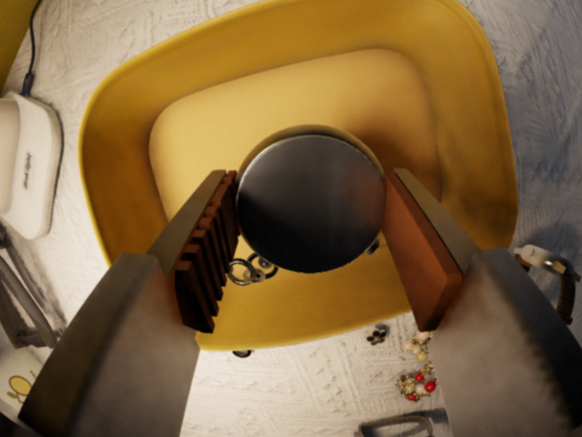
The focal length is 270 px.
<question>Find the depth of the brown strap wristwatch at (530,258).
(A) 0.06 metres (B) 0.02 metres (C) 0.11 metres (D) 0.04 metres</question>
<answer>C</answer>
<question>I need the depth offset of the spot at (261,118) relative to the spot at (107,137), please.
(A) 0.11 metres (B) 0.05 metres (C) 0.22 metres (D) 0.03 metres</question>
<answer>D</answer>
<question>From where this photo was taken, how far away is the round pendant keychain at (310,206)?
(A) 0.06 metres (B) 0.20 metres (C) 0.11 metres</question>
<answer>A</answer>
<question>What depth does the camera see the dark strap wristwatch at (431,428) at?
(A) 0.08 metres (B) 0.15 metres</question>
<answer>B</answer>
